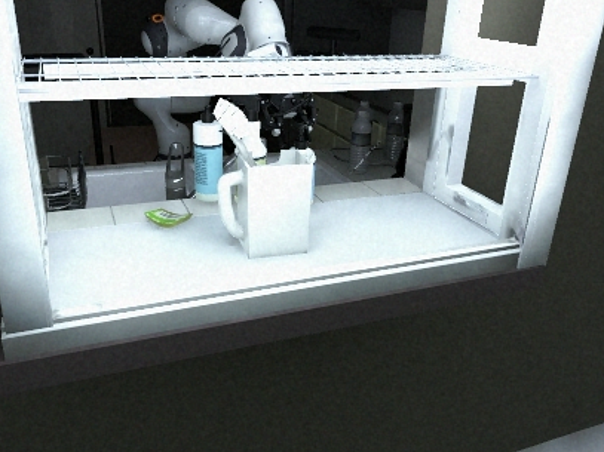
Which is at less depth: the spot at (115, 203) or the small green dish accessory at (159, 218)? the small green dish accessory at (159, 218)
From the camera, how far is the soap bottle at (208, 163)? 1.23 metres
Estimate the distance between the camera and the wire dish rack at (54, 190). 1.41 metres
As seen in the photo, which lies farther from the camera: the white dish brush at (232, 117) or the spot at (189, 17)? the spot at (189, 17)
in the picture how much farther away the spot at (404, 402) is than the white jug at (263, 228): 0.66 metres
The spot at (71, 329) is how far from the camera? 0.79 metres
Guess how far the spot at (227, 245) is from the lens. 1.07 metres
